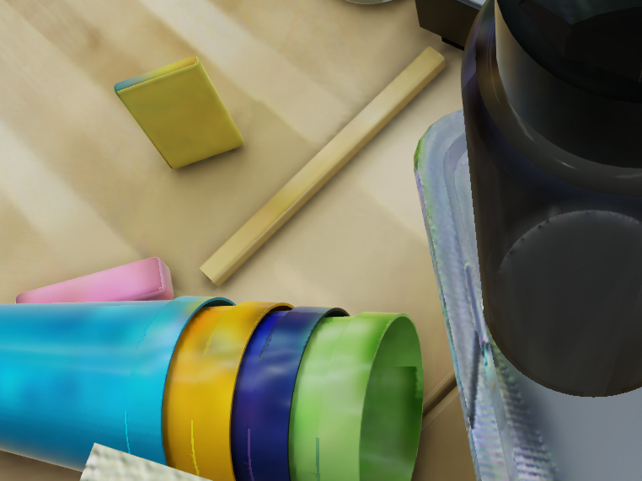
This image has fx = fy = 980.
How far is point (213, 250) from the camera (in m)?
0.507
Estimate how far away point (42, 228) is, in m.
0.531
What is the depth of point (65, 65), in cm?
56.3
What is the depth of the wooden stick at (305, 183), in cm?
50.7
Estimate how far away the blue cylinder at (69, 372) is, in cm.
44.0
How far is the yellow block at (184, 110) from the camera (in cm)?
50.7
